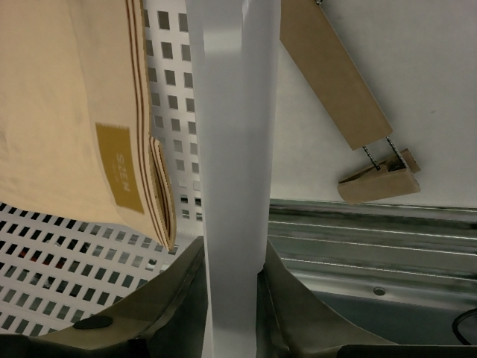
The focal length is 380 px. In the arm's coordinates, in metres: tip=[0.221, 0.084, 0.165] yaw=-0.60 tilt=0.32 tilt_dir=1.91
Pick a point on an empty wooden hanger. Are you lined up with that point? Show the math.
Empty wooden hanger: pixel (301, 35)
Going straight down, the gripper lands at: (294, 76)
Error right in the image ≈ 0.004 m
Error up in the image ≈ 0.033 m
Image right, in the arm's axes = (cos(yaw), sin(yaw)) = (cos(-0.60), sin(-0.60)) = (0.825, -0.565)
Image up, in the arm's axes = (-sin(yaw), cos(yaw)) = (0.565, 0.825)
Move = error right * image right + error up * image up = 0.004 * (0.825, -0.565) + 0.033 * (0.565, 0.825) = (0.022, 0.025) m
Target = tip + move = (0.221, 0.084) + (0.022, 0.025) = (0.243, 0.109) m
Distance to move = sqrt(0.022^2 + 0.025^2) = 0.033 m
Lined up (within 0.02 m)? 0.033 >= 0.02, so no
